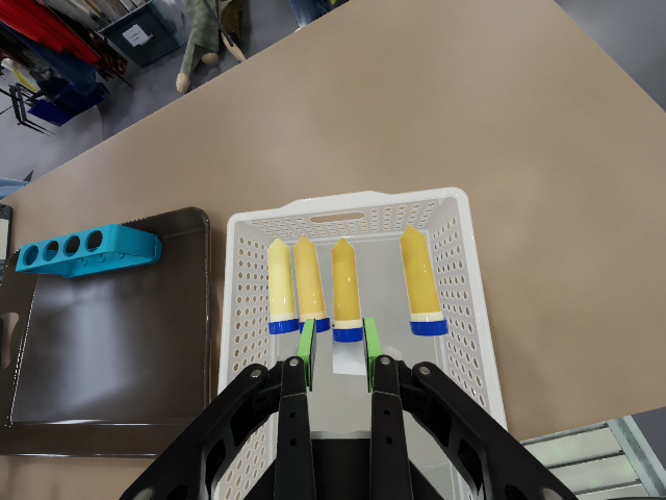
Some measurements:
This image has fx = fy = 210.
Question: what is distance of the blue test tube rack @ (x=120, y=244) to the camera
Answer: 0.264 metres

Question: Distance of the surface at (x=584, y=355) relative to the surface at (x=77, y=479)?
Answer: 0.604 metres

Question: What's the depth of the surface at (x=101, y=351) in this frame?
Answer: 0.297 metres

